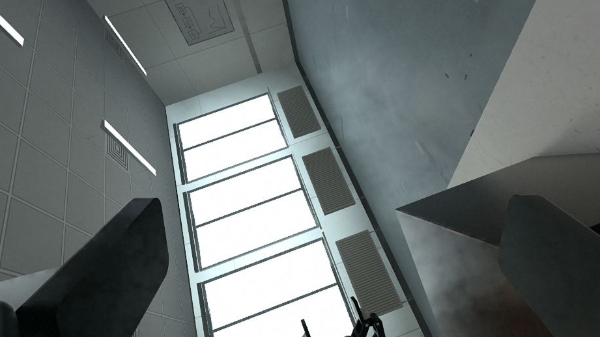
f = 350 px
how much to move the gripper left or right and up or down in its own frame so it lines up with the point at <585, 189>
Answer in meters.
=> right by 0.218 meters; down by 0.073 meters
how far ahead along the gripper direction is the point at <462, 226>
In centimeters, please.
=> 17.1 centimeters
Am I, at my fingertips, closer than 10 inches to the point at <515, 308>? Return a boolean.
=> true
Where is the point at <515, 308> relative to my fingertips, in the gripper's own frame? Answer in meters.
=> right by 0.138 meters; down by 0.134 meters; forward by 0.103 meters
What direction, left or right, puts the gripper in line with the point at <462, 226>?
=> right
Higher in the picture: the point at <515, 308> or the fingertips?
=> the fingertips
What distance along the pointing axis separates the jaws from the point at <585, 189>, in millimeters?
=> 164 millimeters
